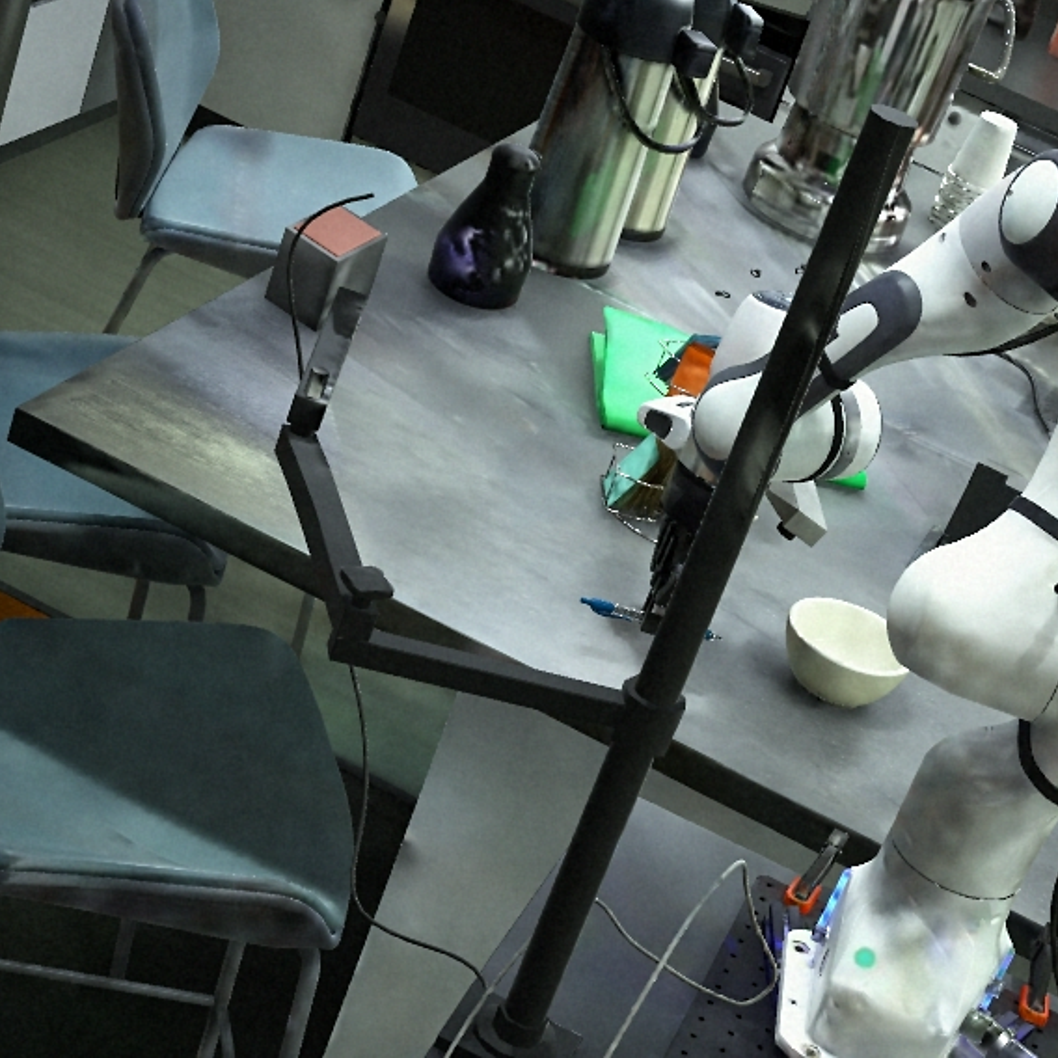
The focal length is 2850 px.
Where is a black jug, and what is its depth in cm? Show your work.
Position in the image: (481, 250)
Endpoints: (465, 305), (519, 145)
Size in the image = sqrt((519 - 465)**2 + (305 - 145)**2) = 169 px
Real size ~ 19.3 cm
Distance = focal length * real size / size in the image = 2850 * 19.3 / 169 = 325.5 cm
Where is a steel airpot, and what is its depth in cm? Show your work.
Position in the image: (619, 84)
Endpoints: (545, 101), (681, 152)
Size in the image = sqrt((681 - 545)**2 + (152 - 101)**2) = 145 px
Real size ~ 17.9 cm
Distance = focal length * real size / size in the image = 2850 * 17.9 / 145 = 351.8 cm
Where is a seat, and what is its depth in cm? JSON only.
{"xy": [194, 839], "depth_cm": 288.4}
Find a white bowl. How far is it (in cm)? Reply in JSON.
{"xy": [835, 643], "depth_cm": 282.8}
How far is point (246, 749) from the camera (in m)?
3.05
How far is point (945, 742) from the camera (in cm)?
219.0
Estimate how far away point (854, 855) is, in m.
2.58
